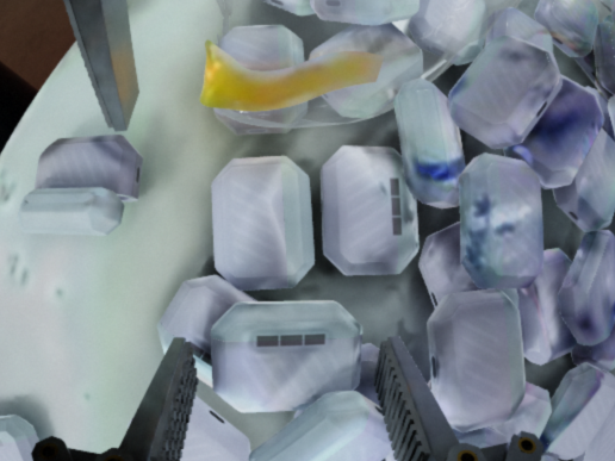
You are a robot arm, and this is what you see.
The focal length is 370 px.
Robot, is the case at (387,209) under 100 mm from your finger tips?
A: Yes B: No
A: Yes
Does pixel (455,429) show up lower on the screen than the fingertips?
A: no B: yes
B: yes
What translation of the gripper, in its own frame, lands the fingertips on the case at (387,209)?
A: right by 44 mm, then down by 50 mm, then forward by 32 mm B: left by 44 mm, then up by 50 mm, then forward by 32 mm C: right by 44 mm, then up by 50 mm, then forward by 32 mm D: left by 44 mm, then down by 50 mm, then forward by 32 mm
C: right by 44 mm, then up by 50 mm, then forward by 32 mm
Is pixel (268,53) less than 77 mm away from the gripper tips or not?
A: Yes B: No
B: No
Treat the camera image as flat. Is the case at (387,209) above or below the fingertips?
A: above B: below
A: above
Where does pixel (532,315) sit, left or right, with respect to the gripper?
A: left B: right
B: right
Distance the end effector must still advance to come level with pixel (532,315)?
10 mm
